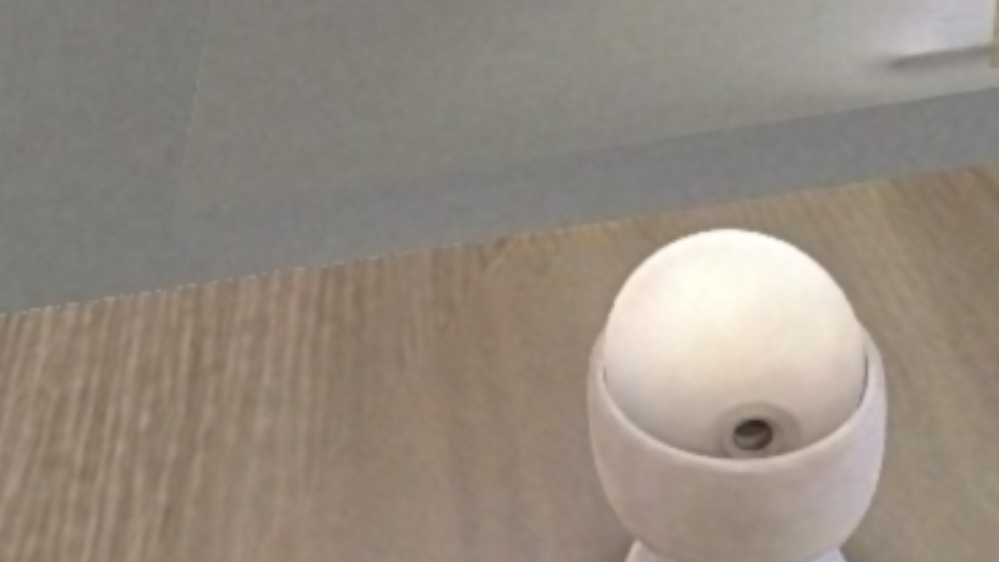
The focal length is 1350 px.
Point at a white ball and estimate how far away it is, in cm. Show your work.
Pixel: (713, 304)
Edges: (603, 345), (861, 345)
Apparent span = 861 - 603 = 258 px
Actual span ≈ 4.0 cm
Depth = focal length · actual span / apparent span = 1350 · 4.0 / 258 = 20.9 cm
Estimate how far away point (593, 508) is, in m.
0.276
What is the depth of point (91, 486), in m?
0.301
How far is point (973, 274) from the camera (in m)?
0.320
